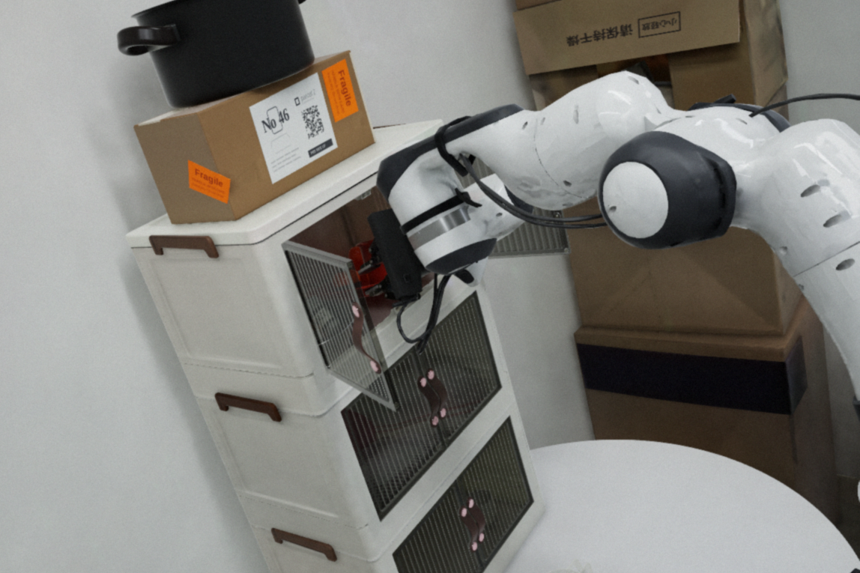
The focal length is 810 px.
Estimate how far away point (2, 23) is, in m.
1.14
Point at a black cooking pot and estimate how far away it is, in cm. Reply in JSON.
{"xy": [196, 33], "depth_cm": 108.4}
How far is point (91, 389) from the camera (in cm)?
126.1
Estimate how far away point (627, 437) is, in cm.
230.9
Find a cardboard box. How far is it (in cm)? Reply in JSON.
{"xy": [200, 177], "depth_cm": 111.2}
